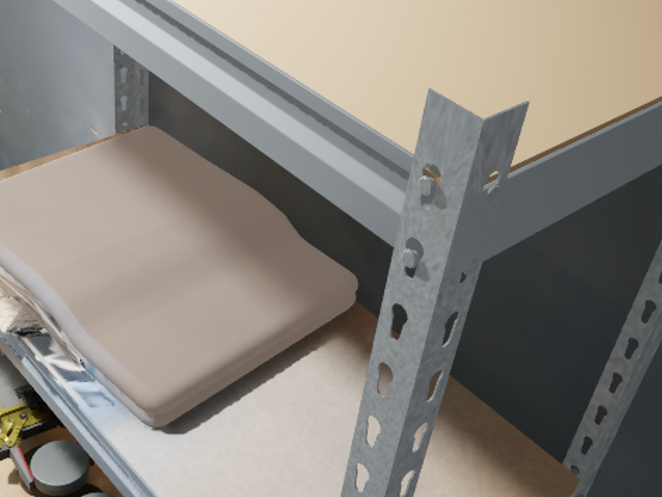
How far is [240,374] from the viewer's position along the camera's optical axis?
3.056ft

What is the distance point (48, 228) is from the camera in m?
0.995

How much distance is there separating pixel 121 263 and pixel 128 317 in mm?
67

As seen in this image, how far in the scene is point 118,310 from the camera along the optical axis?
93.3cm

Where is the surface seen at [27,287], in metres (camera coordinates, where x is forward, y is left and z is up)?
(0.932, 0.311, -0.039)

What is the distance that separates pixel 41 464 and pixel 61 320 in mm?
402

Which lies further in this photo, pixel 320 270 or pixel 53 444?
pixel 53 444

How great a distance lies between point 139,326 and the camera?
36.39 inches

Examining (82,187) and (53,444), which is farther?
(53,444)

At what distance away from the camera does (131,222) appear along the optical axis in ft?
3.347

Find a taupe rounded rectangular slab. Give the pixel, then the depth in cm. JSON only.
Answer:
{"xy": [225, 292], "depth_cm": 98.2}

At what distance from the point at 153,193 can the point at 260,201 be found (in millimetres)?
125

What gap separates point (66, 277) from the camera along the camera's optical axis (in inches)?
36.85

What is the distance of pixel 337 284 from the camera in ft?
3.340

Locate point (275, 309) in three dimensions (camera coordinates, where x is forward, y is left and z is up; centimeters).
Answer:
(97.2, 5.9, -6.4)

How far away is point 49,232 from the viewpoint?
3.247ft

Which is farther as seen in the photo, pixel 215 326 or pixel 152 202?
pixel 152 202

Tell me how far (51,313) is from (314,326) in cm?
27.8
